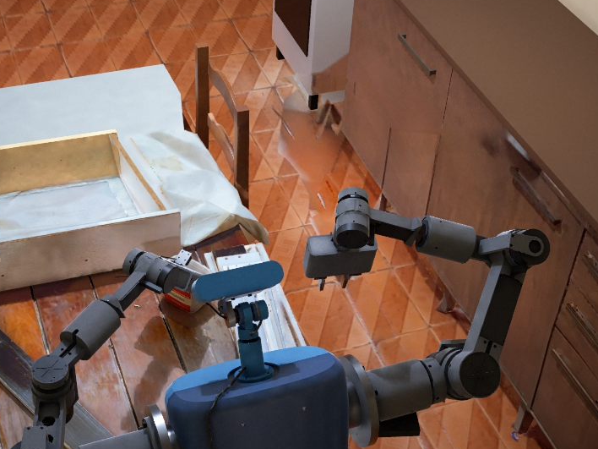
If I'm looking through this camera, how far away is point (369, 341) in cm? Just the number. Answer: 337
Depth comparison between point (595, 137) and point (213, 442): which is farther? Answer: point (595, 137)
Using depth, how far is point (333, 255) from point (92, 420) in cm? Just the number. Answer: 60
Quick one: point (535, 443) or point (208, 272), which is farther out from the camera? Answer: point (535, 443)
